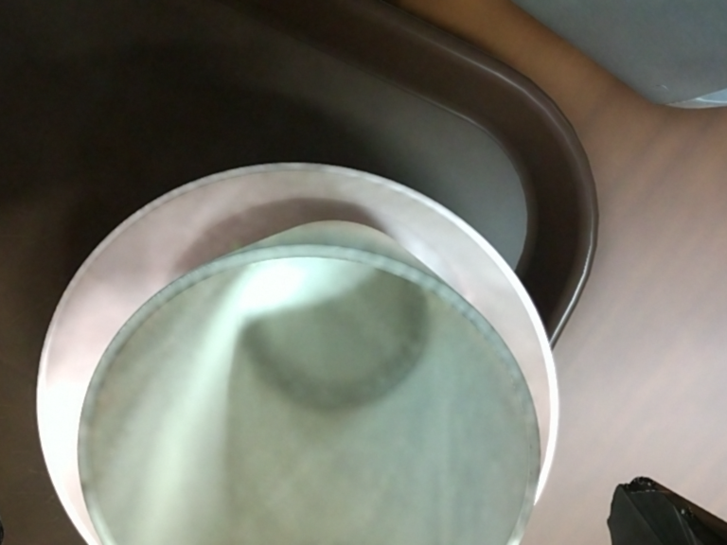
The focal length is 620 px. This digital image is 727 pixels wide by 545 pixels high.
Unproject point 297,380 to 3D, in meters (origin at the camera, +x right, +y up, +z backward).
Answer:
(-0.019, -0.032, -0.186)

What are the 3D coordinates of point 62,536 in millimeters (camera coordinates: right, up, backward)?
(-98, -86, -205)

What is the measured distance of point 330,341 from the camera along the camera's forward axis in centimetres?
18.4

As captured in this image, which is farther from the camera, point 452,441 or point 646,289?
point 646,289

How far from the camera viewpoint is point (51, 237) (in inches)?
7.21

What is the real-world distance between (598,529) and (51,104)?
0.708ft

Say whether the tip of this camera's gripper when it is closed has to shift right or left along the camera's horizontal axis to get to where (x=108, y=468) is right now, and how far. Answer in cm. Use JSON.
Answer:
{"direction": "left", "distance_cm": 3.7}

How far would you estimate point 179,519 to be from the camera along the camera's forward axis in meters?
0.122

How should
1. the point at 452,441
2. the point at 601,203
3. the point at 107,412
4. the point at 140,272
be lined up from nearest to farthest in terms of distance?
the point at 107,412
the point at 452,441
the point at 140,272
the point at 601,203

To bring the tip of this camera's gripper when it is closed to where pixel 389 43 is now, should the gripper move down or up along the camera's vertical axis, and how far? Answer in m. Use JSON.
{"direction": "up", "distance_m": 0.094}

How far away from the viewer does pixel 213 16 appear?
170 millimetres

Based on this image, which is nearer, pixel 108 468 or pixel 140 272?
pixel 108 468

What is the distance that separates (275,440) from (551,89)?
12.4cm

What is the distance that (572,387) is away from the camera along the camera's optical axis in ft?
0.651

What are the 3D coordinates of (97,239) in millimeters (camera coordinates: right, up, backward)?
(-77, 9, -183)

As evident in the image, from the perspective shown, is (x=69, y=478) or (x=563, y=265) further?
(x=563, y=265)

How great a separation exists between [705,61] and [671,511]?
0.100 metres

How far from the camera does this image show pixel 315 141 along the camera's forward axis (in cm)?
17.7

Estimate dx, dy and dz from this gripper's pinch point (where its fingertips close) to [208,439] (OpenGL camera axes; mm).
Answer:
(-29, -3, -51)

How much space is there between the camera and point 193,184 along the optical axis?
0.132 meters

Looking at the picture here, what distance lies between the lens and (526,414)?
99 mm

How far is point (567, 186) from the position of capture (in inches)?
6.62

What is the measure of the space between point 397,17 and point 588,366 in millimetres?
120

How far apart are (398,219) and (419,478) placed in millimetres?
68

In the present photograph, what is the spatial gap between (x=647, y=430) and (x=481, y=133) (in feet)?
0.366

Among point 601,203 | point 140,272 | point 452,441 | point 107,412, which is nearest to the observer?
point 107,412

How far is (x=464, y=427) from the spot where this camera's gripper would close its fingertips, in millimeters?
51
